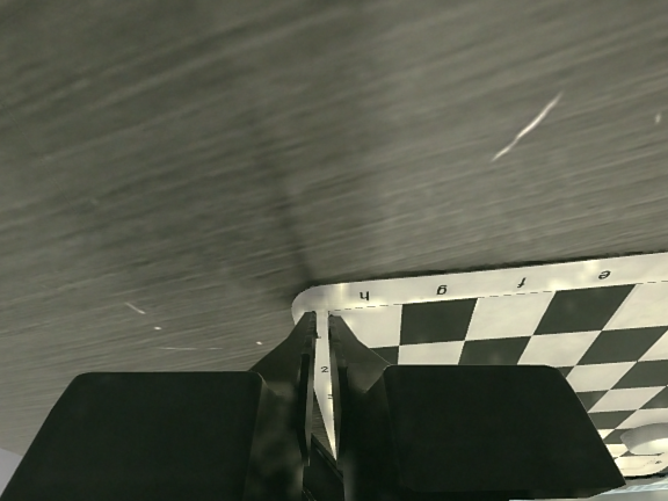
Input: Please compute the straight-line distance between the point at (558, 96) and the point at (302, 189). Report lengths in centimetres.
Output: 8.7 centimetres or so.
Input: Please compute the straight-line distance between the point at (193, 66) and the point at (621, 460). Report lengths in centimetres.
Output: 48.2 centimetres or so.
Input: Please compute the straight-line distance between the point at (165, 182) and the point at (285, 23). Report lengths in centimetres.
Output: 6.7 centimetres or so.
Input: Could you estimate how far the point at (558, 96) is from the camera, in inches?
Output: Approximately 3.9 inches.
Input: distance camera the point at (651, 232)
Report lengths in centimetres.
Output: Roughly 13.4 centimetres.
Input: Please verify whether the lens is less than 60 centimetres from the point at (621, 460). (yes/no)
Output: Yes
